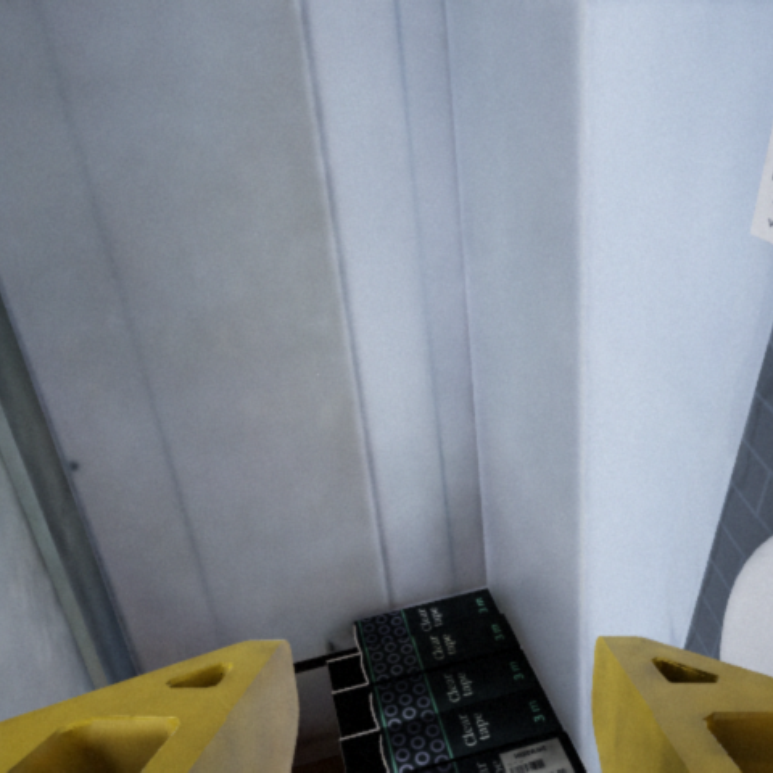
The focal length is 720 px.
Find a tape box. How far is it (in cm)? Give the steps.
Location: (512, 667)
Opposite edges: (341, 750), (523, 650)
Size in the image = √((523 − 341)² + (750 − 650)²) = 208 px
Real size ≈ 15.2 cm
Depth = focal length × real size ÷ size in the image = 720 × 15.2 ÷ 208 = 52.6 cm
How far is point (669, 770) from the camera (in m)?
0.061
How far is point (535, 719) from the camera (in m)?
0.494
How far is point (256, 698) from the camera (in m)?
0.076
